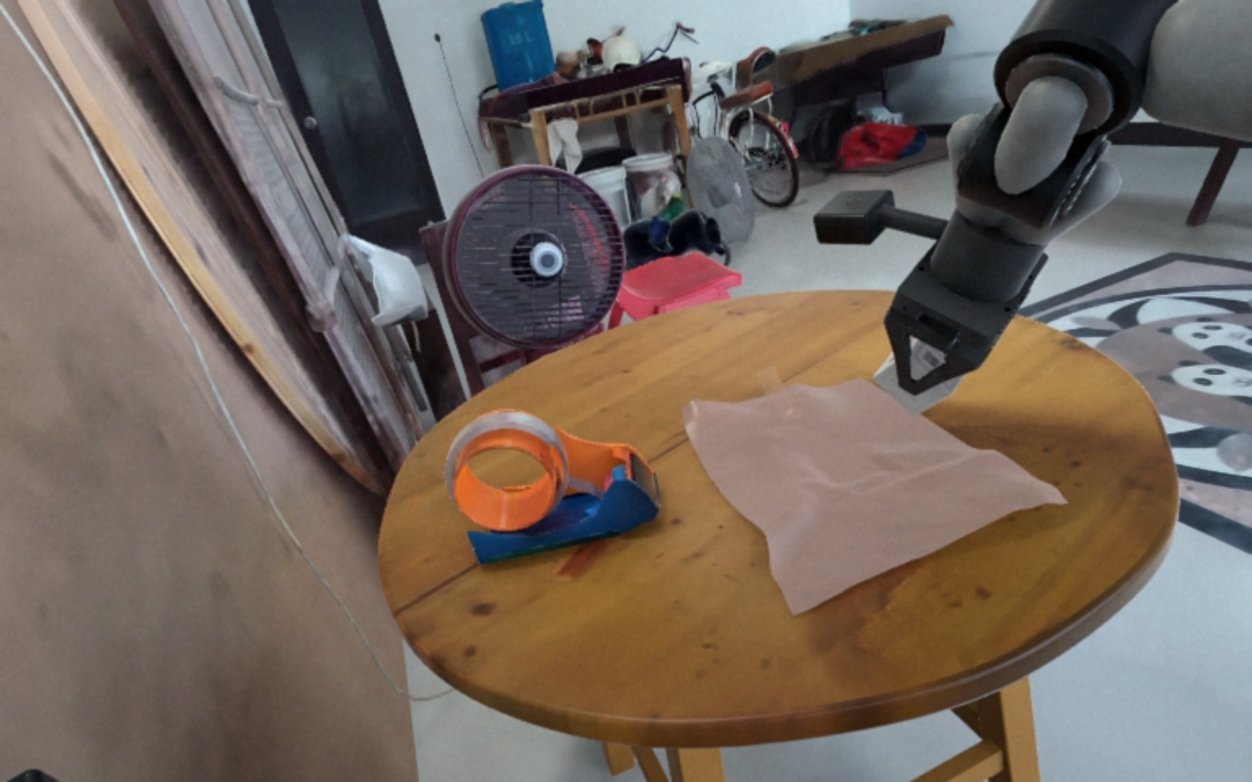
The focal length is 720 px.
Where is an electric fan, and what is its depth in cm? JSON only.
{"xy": [545, 297], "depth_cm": 124.6}
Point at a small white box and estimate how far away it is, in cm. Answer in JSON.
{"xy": [928, 399], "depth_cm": 52.6}
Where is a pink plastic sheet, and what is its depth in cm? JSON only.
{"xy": [863, 486], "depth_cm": 52.3}
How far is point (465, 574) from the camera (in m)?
0.536
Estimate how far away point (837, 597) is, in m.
0.437
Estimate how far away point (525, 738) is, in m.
1.075
